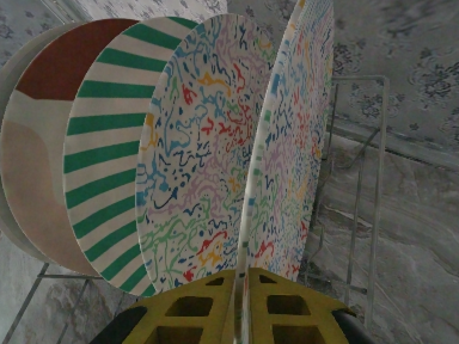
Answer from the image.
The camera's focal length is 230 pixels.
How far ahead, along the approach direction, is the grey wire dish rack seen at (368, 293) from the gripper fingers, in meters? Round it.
0.06m.
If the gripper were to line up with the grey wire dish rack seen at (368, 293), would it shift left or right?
My answer: right.
